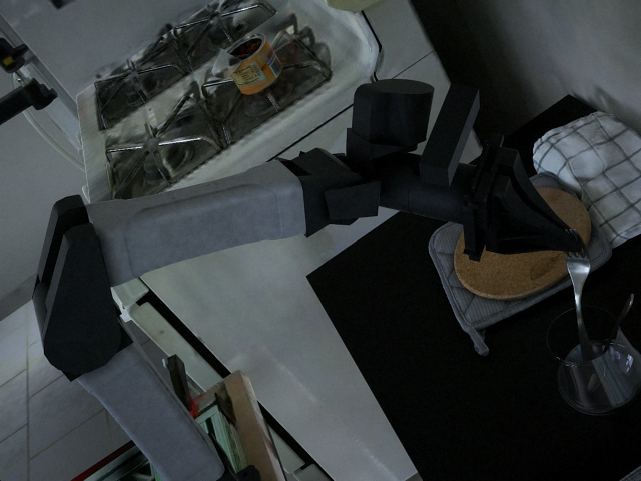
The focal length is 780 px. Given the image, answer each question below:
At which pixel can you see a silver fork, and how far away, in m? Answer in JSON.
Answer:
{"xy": [579, 275], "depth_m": 0.752}

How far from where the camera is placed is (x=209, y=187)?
2.242 feet

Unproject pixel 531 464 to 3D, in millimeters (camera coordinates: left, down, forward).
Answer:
(-220, 234, 816)

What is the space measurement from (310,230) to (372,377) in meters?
0.363

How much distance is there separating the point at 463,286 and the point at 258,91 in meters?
0.493

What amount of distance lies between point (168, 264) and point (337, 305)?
0.498 meters

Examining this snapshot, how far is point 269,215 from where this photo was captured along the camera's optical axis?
2.253 ft

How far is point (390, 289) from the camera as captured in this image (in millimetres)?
1106

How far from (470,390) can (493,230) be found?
0.897 feet

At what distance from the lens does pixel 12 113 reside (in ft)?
3.485

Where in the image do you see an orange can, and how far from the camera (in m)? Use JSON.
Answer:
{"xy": [260, 66], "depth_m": 1.260}

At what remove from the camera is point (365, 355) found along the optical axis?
1.041 metres

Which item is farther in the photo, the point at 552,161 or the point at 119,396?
the point at 552,161

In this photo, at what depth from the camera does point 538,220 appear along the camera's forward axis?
70.7 cm

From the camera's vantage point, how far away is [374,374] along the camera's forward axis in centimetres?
101.0

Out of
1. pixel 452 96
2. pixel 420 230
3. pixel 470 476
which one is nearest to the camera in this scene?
pixel 452 96

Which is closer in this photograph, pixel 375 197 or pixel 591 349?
pixel 375 197

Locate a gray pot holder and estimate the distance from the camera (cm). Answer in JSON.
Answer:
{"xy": [474, 319], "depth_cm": 97.6}

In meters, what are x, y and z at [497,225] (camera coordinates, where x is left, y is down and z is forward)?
(-0.163, -0.014, 0.717)

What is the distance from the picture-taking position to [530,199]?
2.328ft
